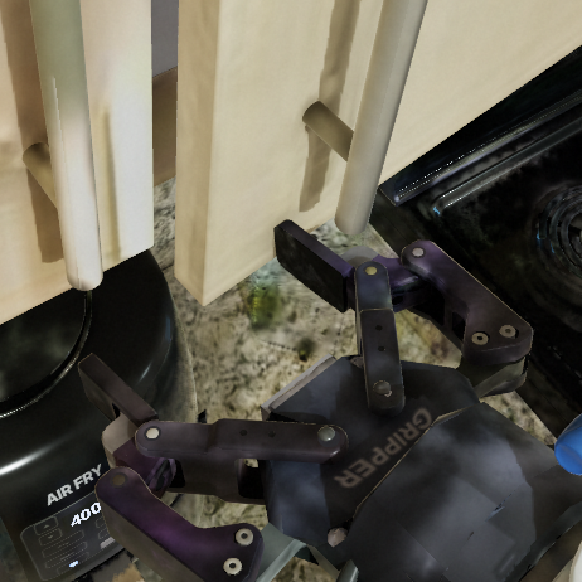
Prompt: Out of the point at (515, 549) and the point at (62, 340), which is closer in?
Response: The point at (515, 549)

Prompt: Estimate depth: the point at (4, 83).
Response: 32.8 cm

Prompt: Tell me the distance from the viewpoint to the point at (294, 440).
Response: 35.9 cm

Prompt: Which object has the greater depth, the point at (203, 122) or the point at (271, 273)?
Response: The point at (271, 273)

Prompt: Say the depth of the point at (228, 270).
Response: 43.2 cm

